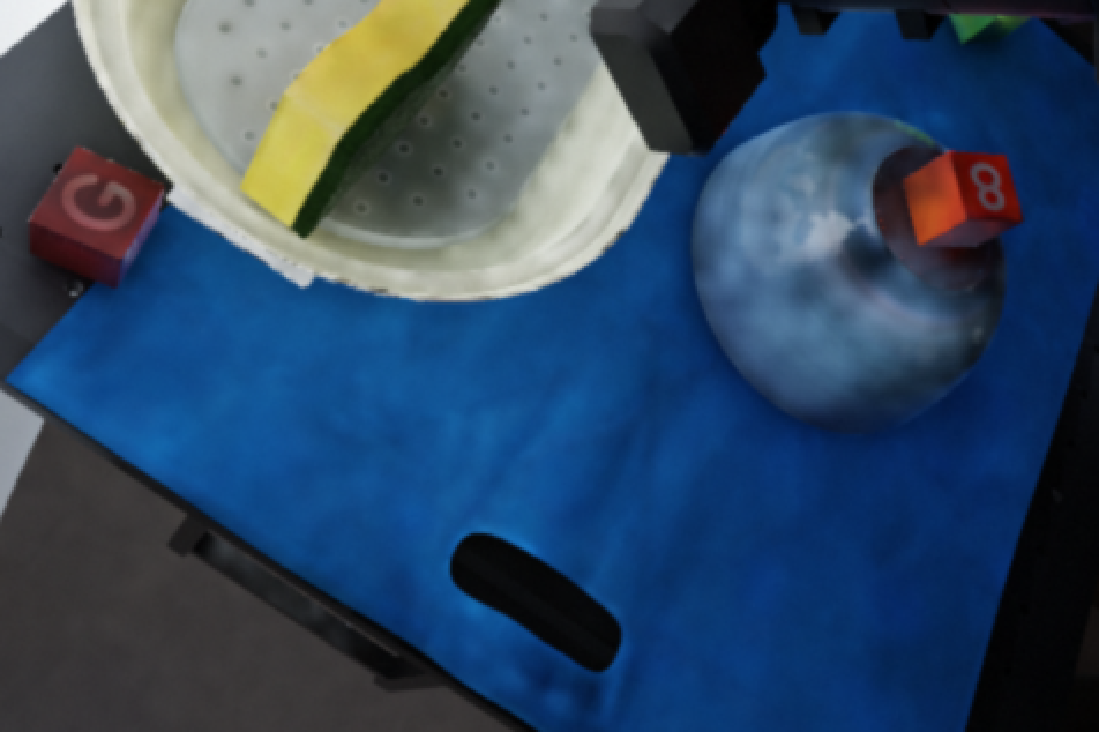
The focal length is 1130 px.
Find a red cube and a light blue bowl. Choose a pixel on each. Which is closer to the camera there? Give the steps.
Red cube: at (102, 248), depth ≈ 35.4 cm
Light blue bowl: at (806, 252), depth ≈ 44.8 cm
Compare the depths: 35.4 < 44.8
Answer: red cube
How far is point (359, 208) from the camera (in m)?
0.42
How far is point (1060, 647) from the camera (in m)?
0.50
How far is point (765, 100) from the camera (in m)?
0.54
